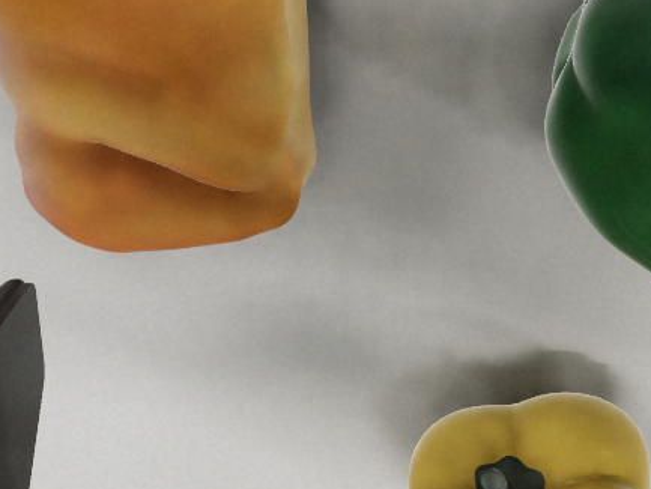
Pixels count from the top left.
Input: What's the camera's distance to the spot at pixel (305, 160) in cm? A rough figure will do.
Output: 20 cm
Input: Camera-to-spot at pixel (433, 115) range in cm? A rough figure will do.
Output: 22 cm
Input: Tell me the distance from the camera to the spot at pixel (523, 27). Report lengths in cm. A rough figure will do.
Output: 20 cm
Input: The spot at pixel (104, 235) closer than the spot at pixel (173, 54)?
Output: No
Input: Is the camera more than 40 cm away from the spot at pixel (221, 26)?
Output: No
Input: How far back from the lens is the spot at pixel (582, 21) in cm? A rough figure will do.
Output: 17 cm
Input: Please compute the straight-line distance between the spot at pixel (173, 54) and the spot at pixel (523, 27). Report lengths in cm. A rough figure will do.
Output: 8 cm
